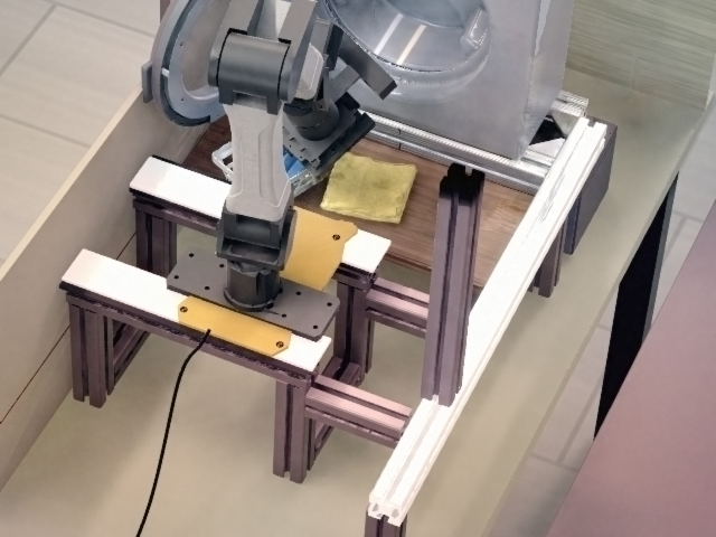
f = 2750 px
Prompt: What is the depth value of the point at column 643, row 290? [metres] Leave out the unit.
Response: 4.07

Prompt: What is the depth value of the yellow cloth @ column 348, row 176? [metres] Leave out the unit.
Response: 3.51

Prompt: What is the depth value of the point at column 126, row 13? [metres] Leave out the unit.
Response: 5.01

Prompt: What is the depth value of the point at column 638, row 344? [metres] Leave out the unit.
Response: 4.16

